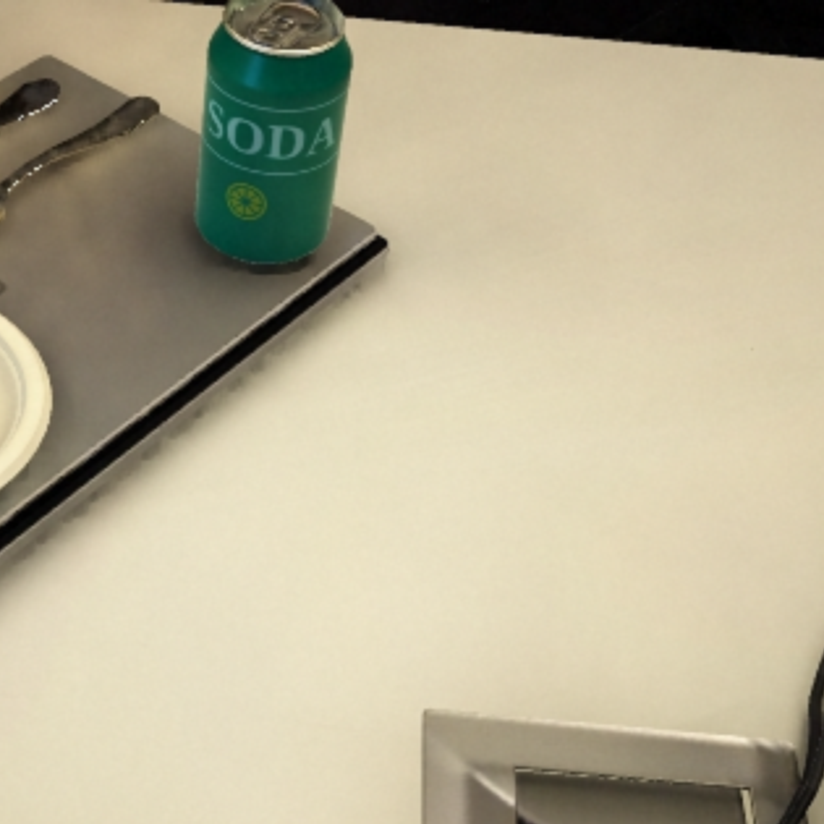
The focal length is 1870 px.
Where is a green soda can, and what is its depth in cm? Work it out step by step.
Pixel: (268, 61)
Opposite edges: (201, 125), (342, 135)
Size in the image = √((342 − 201)² + (135 − 125)²) = 141 px
Physical size ≈ 6.4 cm
Distance from the camera = focal length × physical size / size in the image = 1870 × 6.4 / 141 = 84.9 cm
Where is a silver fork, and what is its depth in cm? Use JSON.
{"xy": [35, 92], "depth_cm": 97.1}
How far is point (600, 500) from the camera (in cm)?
82.8
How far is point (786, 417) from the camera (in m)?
0.88
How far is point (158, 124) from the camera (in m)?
0.97
